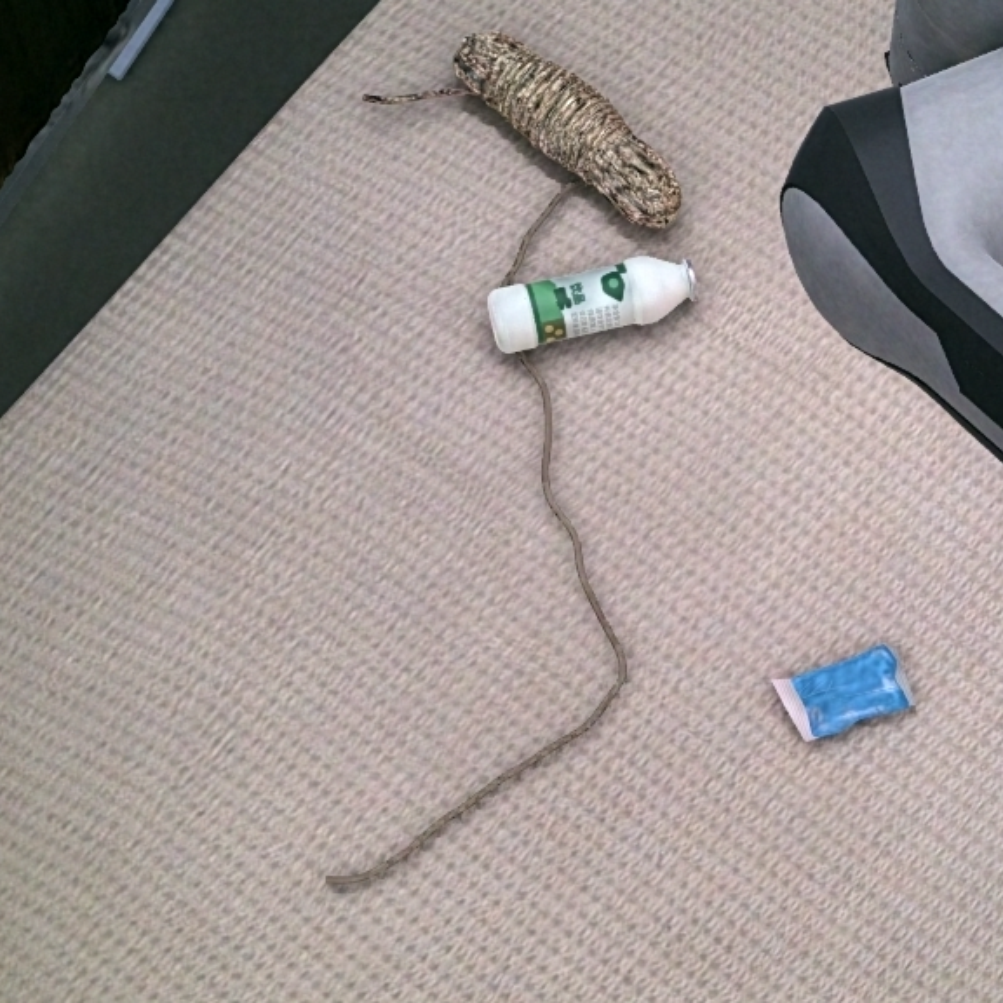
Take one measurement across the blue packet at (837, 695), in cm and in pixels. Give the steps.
Physical span ≈ 6.7 cm
Opposite edges: (787, 712), (905, 673)
Span in pixels = √((905 − 787)² + (712 − 673)²) = 124 px
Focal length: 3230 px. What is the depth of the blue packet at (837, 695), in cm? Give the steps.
Depth = focal length × physical span / span in pixels = 3230 × 6.7 / 124 = 174.5 cm
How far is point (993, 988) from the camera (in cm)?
164.5
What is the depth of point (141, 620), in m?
1.740
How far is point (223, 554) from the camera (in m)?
1.755
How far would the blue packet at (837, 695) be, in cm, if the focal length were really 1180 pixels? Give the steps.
Depth = focal length × physical span / span in pixels = 1180 × 6.7 / 124 = 63.8 cm
